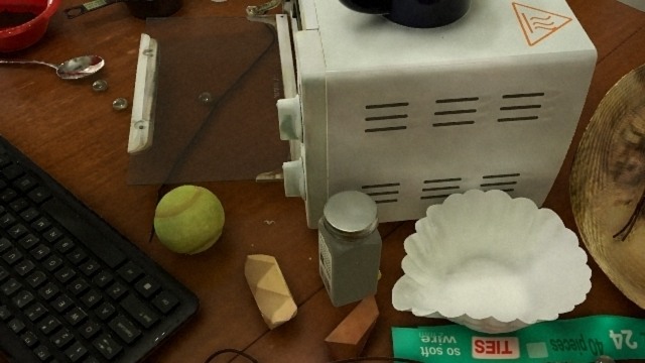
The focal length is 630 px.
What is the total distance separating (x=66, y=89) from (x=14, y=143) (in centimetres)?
9.7

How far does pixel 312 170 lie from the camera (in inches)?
20.24

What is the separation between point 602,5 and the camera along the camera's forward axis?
85.9 cm

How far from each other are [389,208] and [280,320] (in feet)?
0.456

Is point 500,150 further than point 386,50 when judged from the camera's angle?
Yes

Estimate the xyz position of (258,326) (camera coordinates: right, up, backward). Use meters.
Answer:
(-0.055, -0.125, -0.545)

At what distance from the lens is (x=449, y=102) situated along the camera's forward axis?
47.9cm

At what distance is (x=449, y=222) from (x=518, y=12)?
18.7 cm

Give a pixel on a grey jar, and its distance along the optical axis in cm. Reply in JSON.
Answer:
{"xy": [343, 262], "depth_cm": 50.2}

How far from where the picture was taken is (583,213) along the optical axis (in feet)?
1.818

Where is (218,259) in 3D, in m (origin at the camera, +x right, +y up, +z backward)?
(-0.098, -0.073, -0.591)

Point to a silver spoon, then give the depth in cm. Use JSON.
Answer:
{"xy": [79, 65], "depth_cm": 77.7}

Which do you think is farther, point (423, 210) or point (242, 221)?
point (242, 221)

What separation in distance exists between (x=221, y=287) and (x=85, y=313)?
0.382 ft

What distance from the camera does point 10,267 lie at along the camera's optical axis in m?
0.564

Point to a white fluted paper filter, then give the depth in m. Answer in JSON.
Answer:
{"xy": [468, 269], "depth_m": 0.577}

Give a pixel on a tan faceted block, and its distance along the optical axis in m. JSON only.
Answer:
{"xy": [259, 275], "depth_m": 0.547}

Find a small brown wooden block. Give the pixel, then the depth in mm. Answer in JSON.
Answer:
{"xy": [356, 330], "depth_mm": 517}

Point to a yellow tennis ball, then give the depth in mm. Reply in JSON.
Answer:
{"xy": [199, 218], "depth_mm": 553}

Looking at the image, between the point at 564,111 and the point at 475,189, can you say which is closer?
the point at 564,111

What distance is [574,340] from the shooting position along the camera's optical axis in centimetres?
52.3

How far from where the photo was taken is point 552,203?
2.073 feet

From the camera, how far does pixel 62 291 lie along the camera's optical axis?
54.7 centimetres
